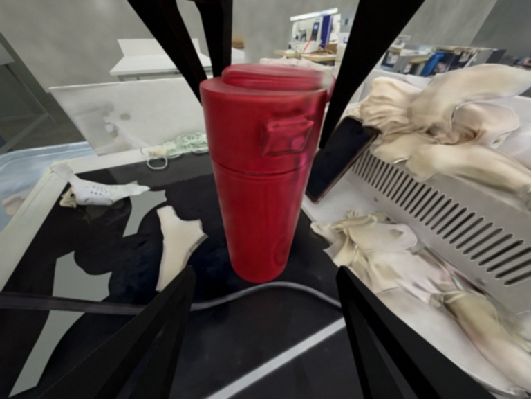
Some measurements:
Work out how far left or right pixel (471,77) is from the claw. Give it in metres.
right by 0.233
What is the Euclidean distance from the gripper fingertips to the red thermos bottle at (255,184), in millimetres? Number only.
55
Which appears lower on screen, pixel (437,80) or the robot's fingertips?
the robot's fingertips
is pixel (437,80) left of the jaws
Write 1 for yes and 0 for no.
0
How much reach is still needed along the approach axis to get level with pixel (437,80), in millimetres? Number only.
211
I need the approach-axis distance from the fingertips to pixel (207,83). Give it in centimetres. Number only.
3.8
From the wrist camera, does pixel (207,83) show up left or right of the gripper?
left
